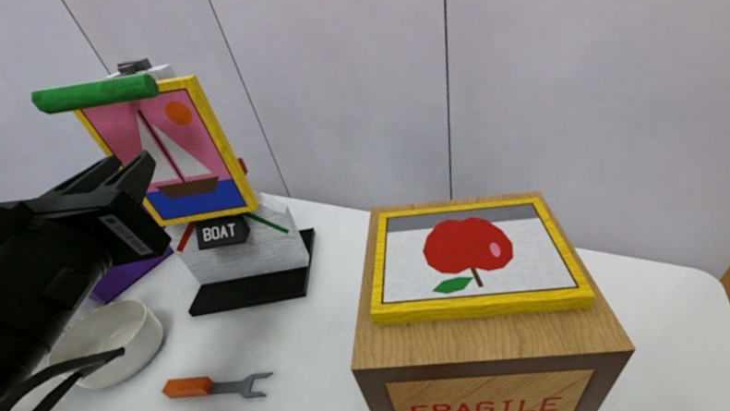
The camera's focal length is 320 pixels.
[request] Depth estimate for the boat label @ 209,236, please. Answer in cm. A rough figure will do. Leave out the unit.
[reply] 49
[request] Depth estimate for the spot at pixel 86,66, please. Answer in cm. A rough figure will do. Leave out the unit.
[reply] 81
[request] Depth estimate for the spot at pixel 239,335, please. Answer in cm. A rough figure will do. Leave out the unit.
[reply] 49
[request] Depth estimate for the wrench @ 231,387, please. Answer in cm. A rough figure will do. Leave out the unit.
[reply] 42
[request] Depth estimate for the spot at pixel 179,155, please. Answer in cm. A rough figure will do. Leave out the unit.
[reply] 42
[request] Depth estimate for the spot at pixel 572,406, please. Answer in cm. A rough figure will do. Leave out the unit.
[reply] 25
